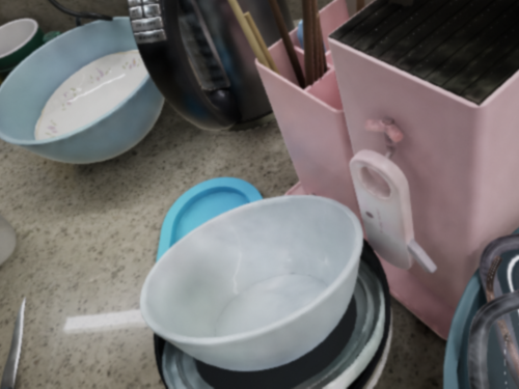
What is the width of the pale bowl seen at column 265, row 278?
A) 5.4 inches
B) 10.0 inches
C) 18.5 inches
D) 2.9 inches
A)
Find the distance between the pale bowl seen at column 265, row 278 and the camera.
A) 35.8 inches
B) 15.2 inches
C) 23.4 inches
B)
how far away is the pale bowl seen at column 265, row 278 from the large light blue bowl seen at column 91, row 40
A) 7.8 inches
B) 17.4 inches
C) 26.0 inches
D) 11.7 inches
B)
